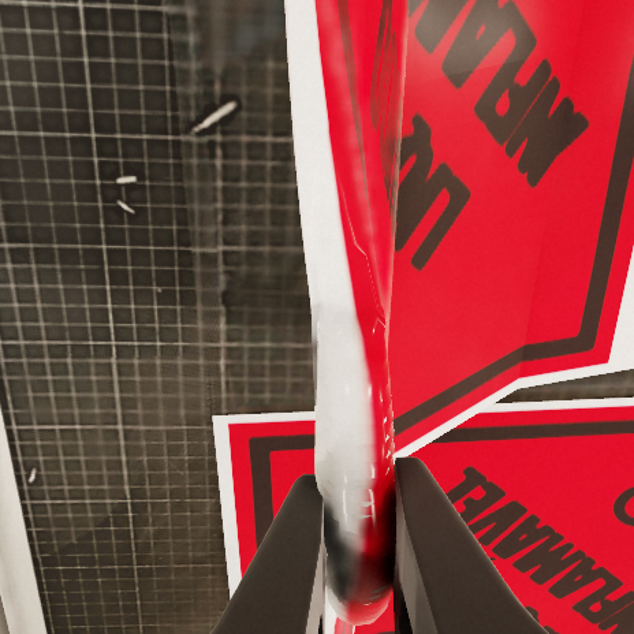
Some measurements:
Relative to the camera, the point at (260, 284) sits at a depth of 0.368 m.
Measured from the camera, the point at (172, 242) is 0.355 m away.
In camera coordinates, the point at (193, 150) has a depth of 0.332 m.
